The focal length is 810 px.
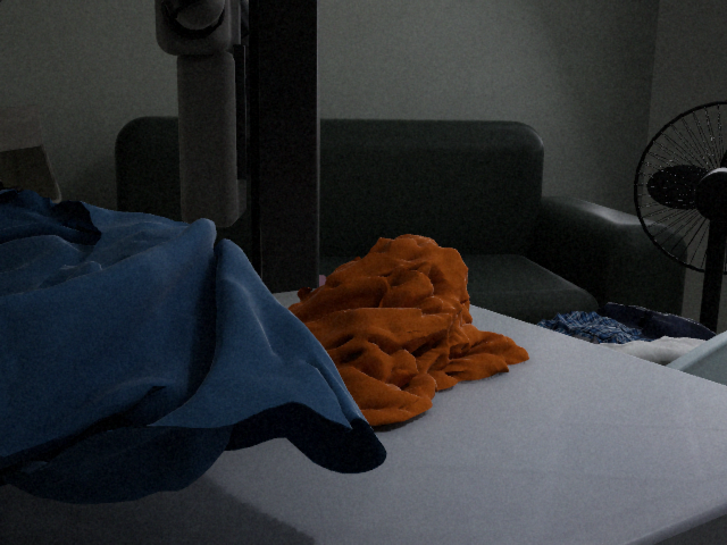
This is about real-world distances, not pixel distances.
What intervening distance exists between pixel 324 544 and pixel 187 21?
2.988 ft

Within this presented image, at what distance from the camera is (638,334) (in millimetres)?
1504

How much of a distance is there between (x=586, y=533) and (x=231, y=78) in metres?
0.988

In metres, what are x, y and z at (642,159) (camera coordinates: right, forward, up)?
(0.673, 1.956, 0.273)

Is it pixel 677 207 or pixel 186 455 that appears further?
pixel 677 207

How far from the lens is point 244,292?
1.930 feet

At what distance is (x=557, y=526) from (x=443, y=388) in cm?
26.5

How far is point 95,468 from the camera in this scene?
17.05 inches

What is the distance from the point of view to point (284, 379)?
48.1cm

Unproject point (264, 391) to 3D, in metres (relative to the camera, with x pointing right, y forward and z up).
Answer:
(-0.056, 0.453, -0.066)

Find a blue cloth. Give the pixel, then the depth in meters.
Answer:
[107, 334], 0.472 meters

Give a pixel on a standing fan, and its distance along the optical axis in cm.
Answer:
(703, 195), 172.9 cm

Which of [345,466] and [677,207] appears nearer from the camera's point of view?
[345,466]

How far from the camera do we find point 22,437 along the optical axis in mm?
408

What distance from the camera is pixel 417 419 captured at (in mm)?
720

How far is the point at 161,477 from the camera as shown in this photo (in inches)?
18.03

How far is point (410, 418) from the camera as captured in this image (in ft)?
2.370

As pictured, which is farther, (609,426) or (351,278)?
(351,278)

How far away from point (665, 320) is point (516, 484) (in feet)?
3.314
